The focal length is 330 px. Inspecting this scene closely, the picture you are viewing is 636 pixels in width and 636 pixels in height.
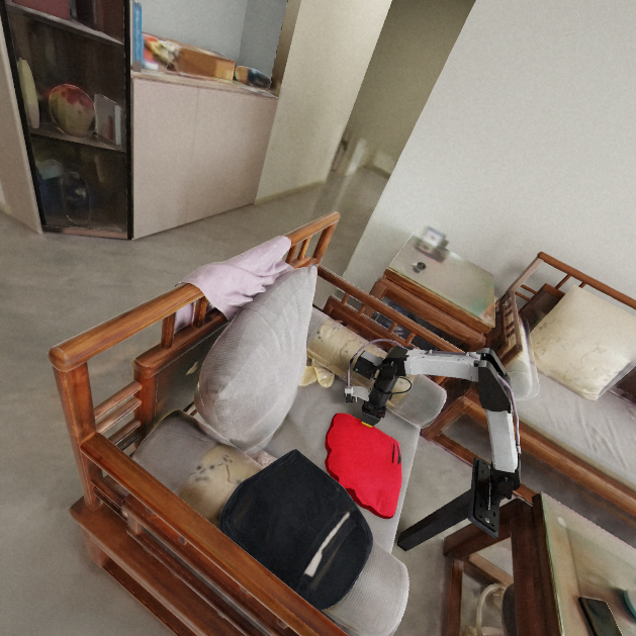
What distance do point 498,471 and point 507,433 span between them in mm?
128

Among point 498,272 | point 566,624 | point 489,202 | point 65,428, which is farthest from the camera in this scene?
point 498,272

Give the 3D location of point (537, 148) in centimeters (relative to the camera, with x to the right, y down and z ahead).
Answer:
(105.5, -81.7, 157.8)

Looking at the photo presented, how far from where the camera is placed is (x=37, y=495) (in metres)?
0.98

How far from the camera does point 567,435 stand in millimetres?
1383

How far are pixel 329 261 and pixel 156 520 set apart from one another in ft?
7.60

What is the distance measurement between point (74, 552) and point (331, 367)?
903 mm

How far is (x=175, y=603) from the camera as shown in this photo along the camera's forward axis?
0.63m

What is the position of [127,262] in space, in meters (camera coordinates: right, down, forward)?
(-1.077, -0.313, 1.847)

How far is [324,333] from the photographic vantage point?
110.0cm

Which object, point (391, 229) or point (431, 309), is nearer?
point (431, 309)

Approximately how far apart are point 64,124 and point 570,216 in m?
2.51

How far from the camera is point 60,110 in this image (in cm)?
150.9

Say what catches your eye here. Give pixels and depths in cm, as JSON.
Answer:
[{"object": "wooden armchair", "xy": [196, 603], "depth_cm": 63.7}, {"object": "lilac cloth", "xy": [215, 283], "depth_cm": 58.5}, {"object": "grey cushion", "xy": [254, 401], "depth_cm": 60.7}, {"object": "red cloth", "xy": [380, 465], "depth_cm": 92.2}, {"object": "dark phone", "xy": [603, 623], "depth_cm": 75.6}]

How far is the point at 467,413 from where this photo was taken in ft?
4.85

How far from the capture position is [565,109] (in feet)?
4.84

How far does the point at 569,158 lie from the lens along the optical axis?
154.7 cm

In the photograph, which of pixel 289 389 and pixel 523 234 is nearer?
pixel 289 389
